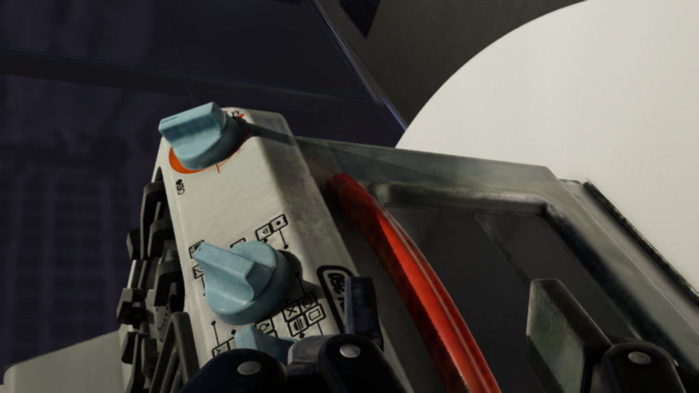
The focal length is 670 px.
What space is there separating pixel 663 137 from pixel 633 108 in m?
0.039

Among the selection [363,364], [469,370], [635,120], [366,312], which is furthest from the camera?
[635,120]

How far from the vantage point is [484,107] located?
721 mm

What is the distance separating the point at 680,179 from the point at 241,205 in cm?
34.4

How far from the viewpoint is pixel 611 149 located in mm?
564

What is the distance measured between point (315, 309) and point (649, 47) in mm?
395

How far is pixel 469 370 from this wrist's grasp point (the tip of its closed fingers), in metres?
0.131

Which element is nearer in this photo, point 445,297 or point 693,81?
point 445,297

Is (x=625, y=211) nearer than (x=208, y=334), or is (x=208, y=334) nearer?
(x=208, y=334)

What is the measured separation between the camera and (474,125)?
0.736 metres

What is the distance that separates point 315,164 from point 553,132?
0.288 m

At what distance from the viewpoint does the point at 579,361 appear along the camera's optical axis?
13.5 cm

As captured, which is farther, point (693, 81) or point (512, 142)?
point (512, 142)

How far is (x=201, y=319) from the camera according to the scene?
314mm

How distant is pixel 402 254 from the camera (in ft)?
1.128

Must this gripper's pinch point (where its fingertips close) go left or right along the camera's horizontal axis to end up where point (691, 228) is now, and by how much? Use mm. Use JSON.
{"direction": "right", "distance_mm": 227}

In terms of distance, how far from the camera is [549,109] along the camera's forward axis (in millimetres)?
633

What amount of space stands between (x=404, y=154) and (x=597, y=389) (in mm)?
369

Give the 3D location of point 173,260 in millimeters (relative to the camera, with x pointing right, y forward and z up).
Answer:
(-95, 361, -35)

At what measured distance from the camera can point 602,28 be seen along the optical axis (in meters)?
0.582

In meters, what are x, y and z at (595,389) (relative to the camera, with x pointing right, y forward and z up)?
(0.049, 0.131, -0.038)

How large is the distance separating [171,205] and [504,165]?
0.274 m

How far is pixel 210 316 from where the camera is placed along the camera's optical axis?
12.30 inches

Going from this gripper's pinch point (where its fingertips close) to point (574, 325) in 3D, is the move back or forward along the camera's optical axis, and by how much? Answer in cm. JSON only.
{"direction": "back", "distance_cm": 3.0}

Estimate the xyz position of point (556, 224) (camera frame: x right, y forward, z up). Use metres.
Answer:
(0.156, 0.500, -0.021)

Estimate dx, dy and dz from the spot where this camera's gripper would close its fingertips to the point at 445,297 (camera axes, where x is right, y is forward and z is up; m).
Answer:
(0.020, 0.157, -0.020)

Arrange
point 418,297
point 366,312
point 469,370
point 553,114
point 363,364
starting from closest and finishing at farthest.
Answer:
point 363,364, point 366,312, point 469,370, point 418,297, point 553,114
